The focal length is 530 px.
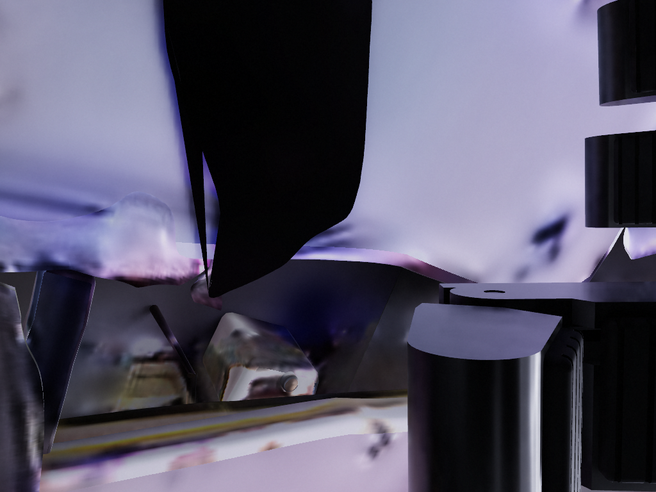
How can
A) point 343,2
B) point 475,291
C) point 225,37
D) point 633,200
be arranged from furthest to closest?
point 343,2
point 225,37
point 633,200
point 475,291

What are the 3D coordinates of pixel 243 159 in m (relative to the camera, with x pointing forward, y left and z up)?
(0.297, 0.047, 0.048)

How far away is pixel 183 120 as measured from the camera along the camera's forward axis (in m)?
0.274

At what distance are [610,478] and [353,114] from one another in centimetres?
27.4

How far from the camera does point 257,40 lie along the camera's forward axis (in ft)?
0.895

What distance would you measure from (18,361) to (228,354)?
970mm

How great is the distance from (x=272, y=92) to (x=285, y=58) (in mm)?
19

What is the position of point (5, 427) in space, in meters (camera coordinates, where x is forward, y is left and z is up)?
(0.290, 0.175, -0.099)

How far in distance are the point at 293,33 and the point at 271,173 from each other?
0.251 feet

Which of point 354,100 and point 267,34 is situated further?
point 354,100

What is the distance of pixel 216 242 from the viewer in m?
0.313

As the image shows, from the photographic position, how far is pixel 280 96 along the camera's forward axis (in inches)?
11.45

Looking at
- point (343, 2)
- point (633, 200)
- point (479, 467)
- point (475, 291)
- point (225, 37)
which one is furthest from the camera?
point (343, 2)

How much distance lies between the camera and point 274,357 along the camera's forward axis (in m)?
1.203

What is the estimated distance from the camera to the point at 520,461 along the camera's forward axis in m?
0.047

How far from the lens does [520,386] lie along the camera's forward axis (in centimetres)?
4.7

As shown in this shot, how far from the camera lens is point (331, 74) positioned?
0.300 meters

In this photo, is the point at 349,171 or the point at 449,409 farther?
the point at 349,171

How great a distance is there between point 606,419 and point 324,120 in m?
0.264

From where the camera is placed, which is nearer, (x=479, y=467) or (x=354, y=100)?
(x=479, y=467)

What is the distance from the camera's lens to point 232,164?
295mm

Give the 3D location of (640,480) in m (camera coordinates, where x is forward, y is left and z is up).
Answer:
(0.066, -0.039, -0.029)
